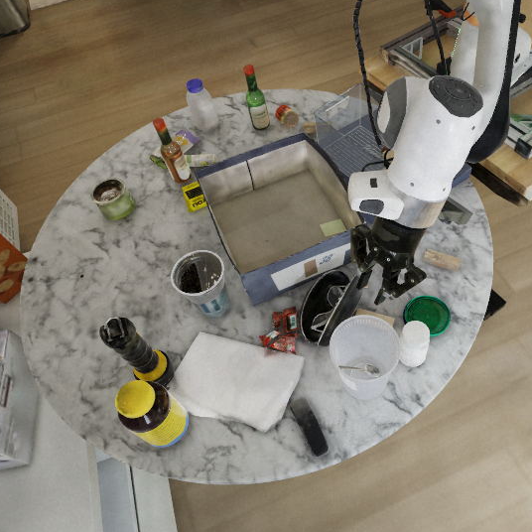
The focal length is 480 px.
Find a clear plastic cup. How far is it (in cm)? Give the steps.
Location: (384, 350)
Endpoints: (350, 317), (384, 388)
Size in pixels = sqrt((384 - 350)^2 + (388 - 317)^2) = 79 px
Actual size: about 14.2 cm
Distance = focal length * actual size / size in pixels = 480 * 14.2 / 79 = 86.3 cm
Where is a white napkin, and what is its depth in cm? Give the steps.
Location: (204, 384)
Endpoints: (176, 368), (289, 396)
Size in pixels = sqrt((289 - 176)^2 + (396 - 368)^2) = 116 px
Actual size: about 22.7 cm
Distance = focal length * actual size / size in pixels = 480 * 22.7 / 116 = 93.9 cm
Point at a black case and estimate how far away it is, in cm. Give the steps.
Location: (315, 302)
Endpoints: (308, 341), (346, 274)
Size in pixels = sqrt((346 - 308)^2 + (341 - 274)^2) = 77 px
Actual size: about 16.1 cm
Distance = focal length * actual size / size in pixels = 480 * 16.1 / 77 = 100.4 cm
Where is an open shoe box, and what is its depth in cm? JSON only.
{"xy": [265, 199], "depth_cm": 115.9}
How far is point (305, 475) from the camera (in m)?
1.510
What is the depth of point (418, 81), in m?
0.624
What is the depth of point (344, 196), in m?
1.045
